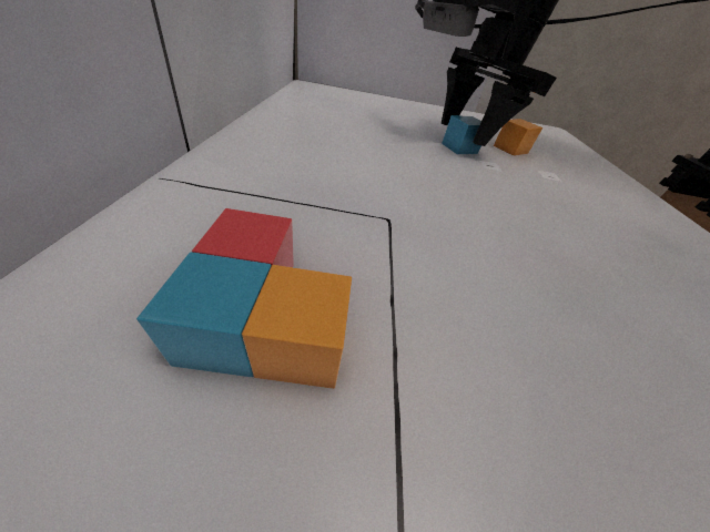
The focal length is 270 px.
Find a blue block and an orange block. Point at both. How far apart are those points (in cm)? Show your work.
Blue block: pixel (212, 296), depth ≈ 11.5 cm
Orange block: pixel (519, 132), depth ≈ 40.5 cm
Gap across the image ≈ 37.2 cm
Depth gap = 40.5 - 11.5 = 29.0 cm
Total distance = √(gap across the image² + depth gap²) = √(37.2² + 29.0²) = 47.2 cm
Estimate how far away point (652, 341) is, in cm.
18.4
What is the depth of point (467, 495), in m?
0.111
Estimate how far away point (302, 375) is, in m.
0.125
